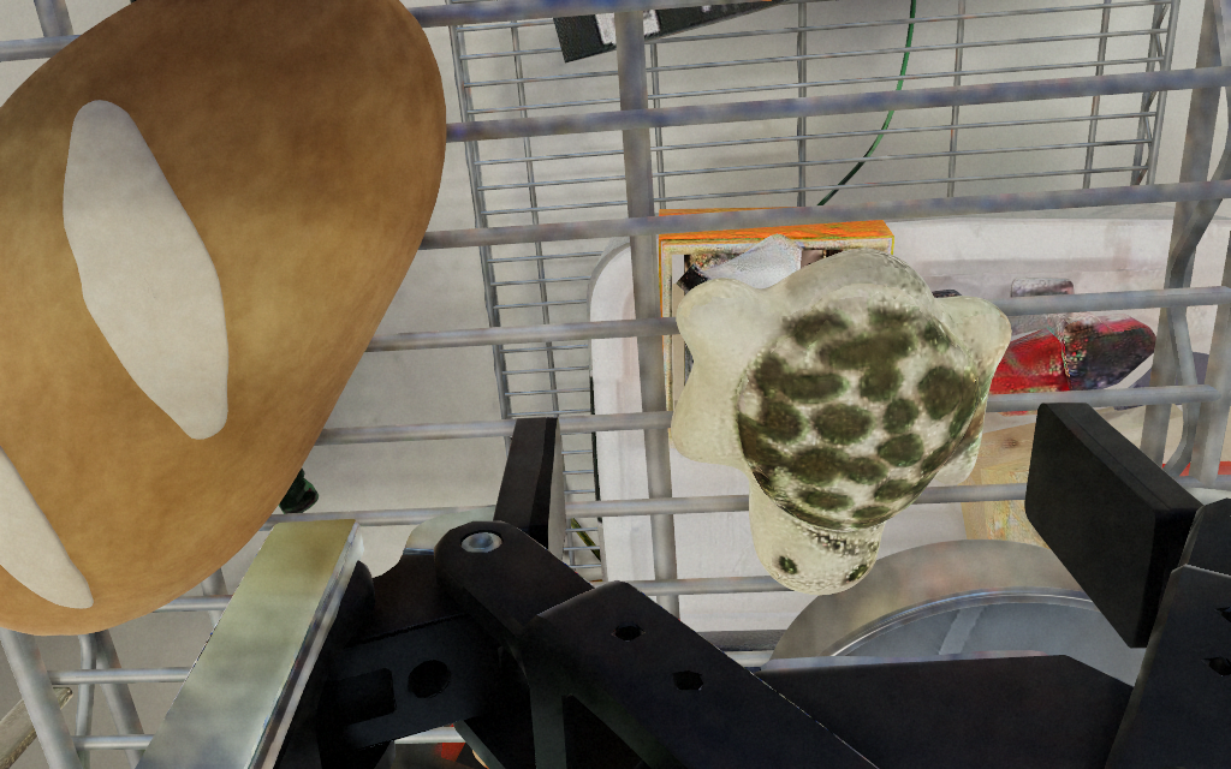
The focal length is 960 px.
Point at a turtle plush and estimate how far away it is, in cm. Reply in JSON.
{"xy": [809, 359], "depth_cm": 15.7}
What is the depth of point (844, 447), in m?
0.160
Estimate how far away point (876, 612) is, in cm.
18.3
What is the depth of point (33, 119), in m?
0.131
